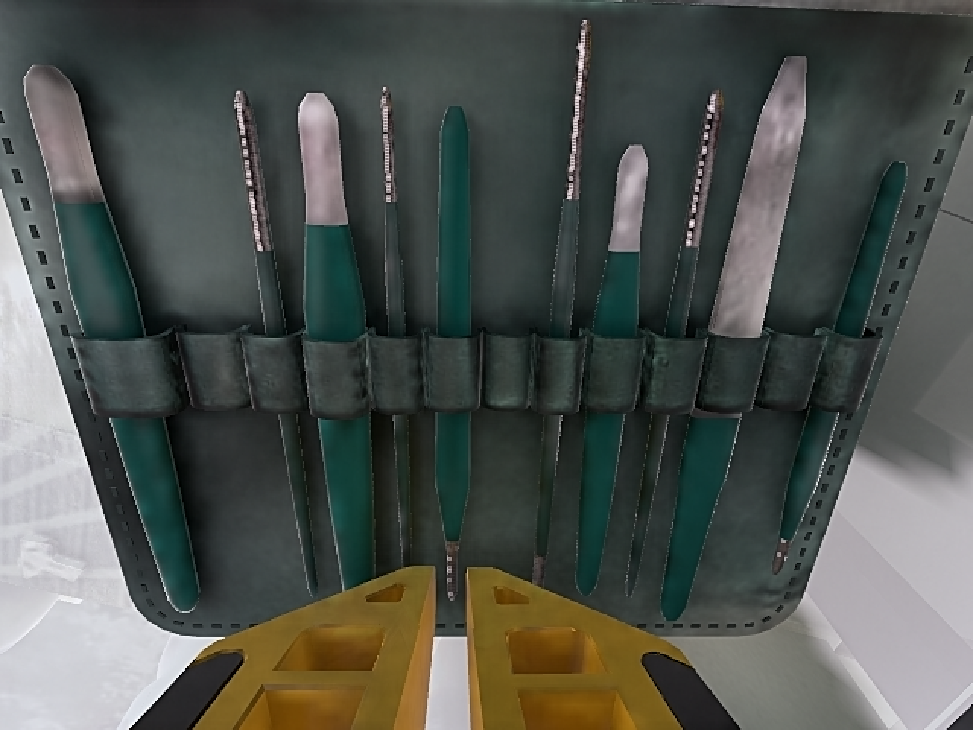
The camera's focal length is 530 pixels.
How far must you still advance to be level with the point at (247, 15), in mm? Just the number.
8
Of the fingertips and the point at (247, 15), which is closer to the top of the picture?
the point at (247, 15)
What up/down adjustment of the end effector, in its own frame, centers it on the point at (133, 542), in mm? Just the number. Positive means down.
-5
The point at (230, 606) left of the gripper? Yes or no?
yes
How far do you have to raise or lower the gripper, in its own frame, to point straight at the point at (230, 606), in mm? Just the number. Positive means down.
11
